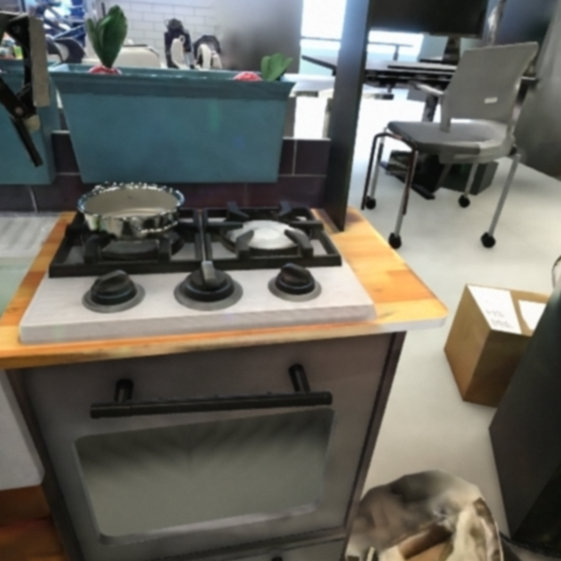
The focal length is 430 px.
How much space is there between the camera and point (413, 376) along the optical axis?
1154 mm

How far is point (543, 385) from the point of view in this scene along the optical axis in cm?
77.0

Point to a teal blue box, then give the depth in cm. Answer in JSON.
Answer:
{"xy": [117, 124], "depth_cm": 47.4}

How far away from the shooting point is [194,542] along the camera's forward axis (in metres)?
0.545

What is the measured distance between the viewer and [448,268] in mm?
1707

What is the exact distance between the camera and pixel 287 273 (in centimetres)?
39.3

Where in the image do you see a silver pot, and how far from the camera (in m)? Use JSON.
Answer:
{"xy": [109, 212], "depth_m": 0.458}

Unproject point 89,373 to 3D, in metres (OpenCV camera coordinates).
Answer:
(-0.166, 0.080, 0.372)

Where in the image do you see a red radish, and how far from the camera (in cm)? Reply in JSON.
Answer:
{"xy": [109, 27], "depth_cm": 44.7}

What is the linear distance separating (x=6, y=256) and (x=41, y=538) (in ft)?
1.045

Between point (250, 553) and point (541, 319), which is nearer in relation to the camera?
point (250, 553)

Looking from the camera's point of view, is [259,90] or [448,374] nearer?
[259,90]

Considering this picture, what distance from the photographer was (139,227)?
0.396 meters

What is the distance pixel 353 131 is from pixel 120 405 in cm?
37.9

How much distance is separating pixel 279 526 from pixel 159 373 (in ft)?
1.052

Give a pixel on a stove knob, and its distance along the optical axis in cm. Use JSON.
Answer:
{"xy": [115, 283], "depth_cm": 35.9}

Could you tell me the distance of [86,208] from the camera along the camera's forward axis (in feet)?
1.396

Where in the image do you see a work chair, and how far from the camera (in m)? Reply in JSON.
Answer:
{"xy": [471, 91], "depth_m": 1.634}

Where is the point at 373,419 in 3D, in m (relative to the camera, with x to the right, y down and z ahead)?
(0.105, 0.157, 0.481)

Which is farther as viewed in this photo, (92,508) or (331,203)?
(331,203)

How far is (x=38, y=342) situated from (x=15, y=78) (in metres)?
0.276

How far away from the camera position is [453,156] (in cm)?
181.2
